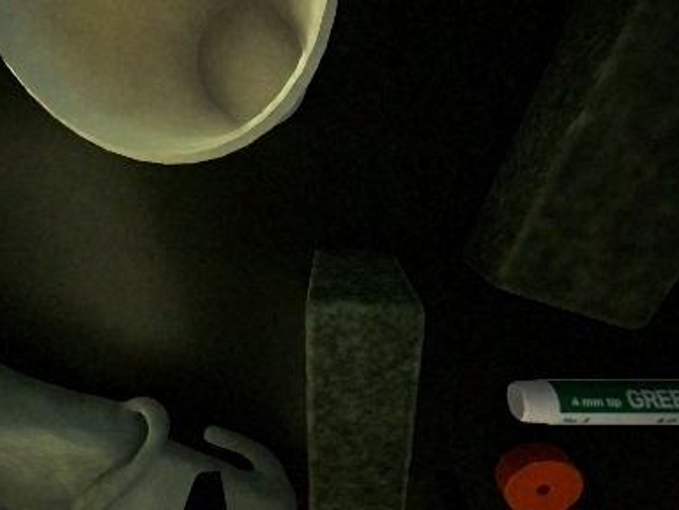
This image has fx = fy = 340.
The grey block located at [349, 394] has a depth from the camera of 91 mm.
Looking through the camera, the surface at [409, 252] is about 136 mm away.
Seen from the camera, the orange disc located at [540, 463] lies at a depth of 155 mm.
The estimated distance from the grey block located at [349, 394] to the surface at [124, 440] is 100 mm.
From the viewpoint of this photo, the surface at [536, 75] is 118 mm away.
The camera sees the surface at [43, 376] at a depth of 150 mm.
